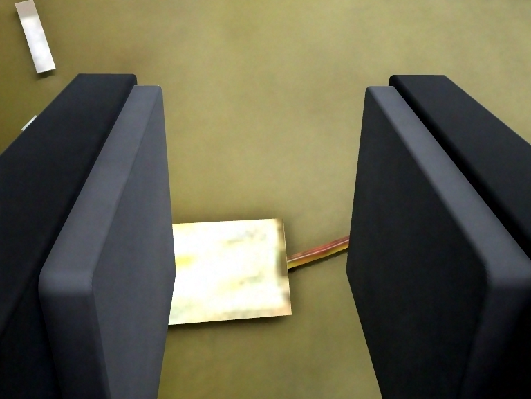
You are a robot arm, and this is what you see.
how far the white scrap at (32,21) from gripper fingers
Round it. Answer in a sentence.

The white scrap at (32,21) is located 0.10 m from the end effector's fingertips.

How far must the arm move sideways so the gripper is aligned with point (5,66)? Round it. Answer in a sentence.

The lateral shift required before the jaws line up with point (5,66) is 0.06 m to the left.

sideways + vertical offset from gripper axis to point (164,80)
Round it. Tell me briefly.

You'd move 0.02 m to the left and 0.01 m down.

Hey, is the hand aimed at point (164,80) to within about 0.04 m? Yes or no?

Yes

